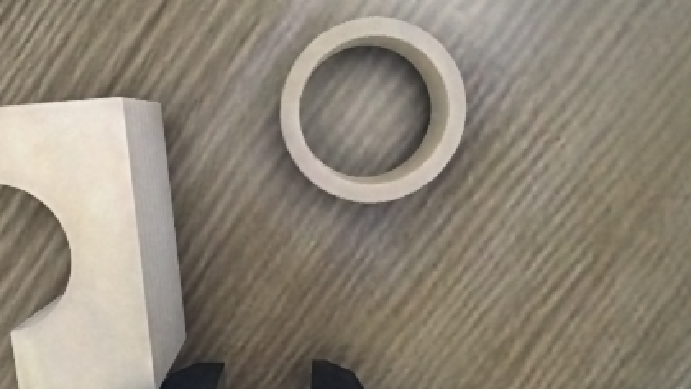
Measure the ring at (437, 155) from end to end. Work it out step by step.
Real size ≈ 4.1 cm
Edge pixels: (373, 16), (373, 201)
Apparent size = 201 − 16 = 185 px
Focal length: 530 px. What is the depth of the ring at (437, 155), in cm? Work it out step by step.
Depth = focal length × real size / apparent size = 530 × 4.1 / 185 = 11.7 cm
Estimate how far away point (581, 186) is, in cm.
13.6
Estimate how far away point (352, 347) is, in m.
0.140
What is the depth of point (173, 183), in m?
0.136
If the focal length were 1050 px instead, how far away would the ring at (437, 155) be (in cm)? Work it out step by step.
Depth = focal length × real size / apparent size = 1050 × 4.1 / 185 = 23.3 cm
